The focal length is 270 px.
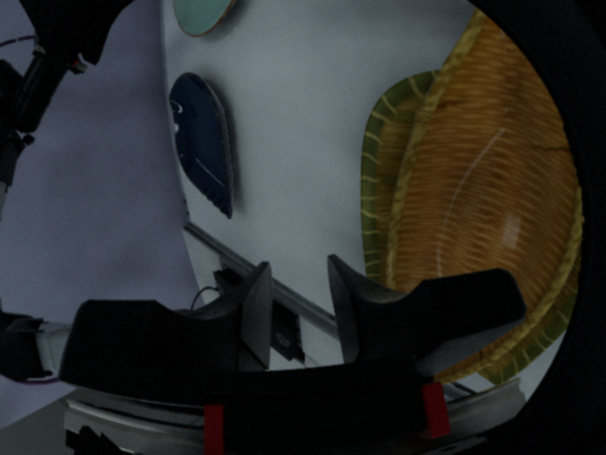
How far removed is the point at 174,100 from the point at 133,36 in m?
0.224

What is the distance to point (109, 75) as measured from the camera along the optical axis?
0.367 meters

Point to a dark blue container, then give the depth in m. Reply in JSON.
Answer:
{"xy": [205, 113], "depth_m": 0.334}

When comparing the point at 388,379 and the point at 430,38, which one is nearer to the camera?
the point at 388,379

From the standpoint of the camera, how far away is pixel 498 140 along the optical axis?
11.3 centimetres

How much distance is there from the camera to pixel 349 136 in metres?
0.210

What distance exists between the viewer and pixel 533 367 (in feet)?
0.495

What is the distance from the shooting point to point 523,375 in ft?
0.524

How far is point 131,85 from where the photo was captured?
1.341ft

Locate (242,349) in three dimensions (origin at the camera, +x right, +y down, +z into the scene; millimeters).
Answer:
(-21, 42, 87)

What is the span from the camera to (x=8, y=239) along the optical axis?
0.295 meters

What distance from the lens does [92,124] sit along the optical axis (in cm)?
37.9

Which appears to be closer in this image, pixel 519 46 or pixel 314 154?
pixel 519 46

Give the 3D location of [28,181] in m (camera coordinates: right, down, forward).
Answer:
(-0.499, -0.084, 0.311)

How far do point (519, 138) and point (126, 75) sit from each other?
1.942ft

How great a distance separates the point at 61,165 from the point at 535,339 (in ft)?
2.210

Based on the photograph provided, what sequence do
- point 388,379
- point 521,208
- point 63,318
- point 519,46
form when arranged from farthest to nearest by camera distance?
point 63,318 > point 521,208 > point 388,379 > point 519,46

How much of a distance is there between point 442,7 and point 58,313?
2.491 feet
